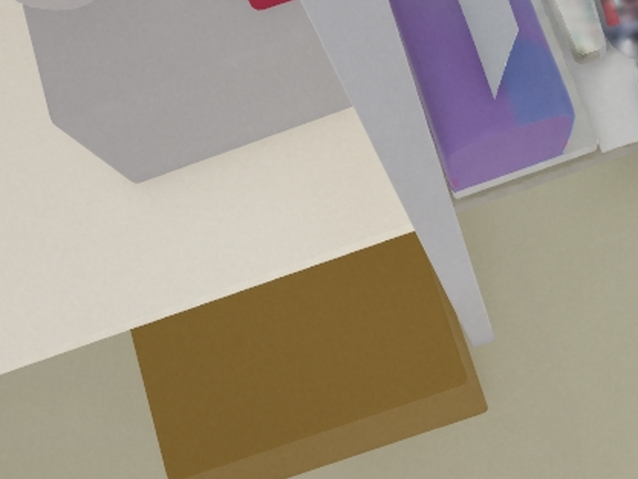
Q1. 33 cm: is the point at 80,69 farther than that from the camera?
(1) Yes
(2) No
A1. 1

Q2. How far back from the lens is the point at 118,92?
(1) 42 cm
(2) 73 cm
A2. 2

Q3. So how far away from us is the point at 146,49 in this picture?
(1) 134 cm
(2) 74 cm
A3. 2

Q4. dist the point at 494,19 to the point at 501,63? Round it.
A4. 3 cm.

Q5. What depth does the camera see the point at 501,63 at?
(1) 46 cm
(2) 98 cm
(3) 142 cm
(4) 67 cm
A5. 4

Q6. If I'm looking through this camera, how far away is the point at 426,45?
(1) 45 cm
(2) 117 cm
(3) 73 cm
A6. 3

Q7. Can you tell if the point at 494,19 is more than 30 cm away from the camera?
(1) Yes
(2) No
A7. 1

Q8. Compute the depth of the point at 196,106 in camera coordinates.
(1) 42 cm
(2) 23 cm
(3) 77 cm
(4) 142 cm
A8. 3

